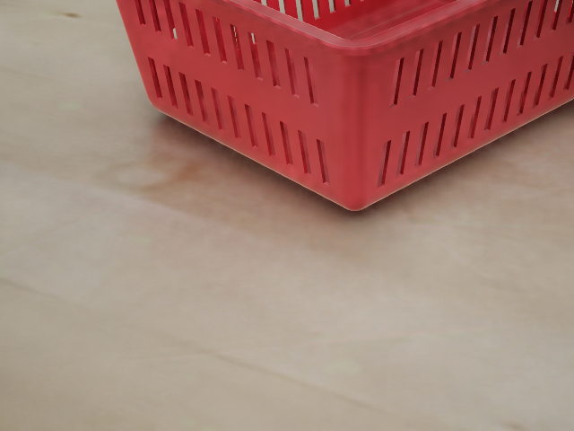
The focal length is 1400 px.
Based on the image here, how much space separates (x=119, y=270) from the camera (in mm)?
349

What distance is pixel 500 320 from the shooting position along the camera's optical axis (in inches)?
12.87

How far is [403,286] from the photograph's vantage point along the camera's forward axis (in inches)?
13.36

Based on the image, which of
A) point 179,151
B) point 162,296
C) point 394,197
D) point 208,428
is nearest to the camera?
point 208,428

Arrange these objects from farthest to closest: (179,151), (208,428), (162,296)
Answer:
(179,151), (162,296), (208,428)

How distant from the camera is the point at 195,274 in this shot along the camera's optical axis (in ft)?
1.14

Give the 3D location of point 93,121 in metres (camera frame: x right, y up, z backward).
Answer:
(-0.058, 0.028, -0.417)

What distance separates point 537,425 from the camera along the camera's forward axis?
29.5 centimetres

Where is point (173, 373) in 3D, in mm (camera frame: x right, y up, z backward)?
(-25, -35, -313)

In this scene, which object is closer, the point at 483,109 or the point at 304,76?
the point at 304,76

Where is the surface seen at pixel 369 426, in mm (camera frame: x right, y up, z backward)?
(17, -44, -296)

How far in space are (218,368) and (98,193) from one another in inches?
3.40

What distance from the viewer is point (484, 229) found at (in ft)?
1.18

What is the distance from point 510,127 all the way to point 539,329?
8.9 cm

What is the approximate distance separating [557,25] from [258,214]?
0.10 meters

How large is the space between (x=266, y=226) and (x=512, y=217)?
64 millimetres

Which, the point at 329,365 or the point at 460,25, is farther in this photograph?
the point at 460,25

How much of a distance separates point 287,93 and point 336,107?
19mm

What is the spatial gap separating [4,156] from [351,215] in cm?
10.4

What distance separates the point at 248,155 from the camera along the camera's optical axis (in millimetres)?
388

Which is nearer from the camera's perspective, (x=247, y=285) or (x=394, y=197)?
(x=247, y=285)

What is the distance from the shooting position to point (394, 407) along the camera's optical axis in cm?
30.1

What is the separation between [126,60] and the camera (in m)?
0.45
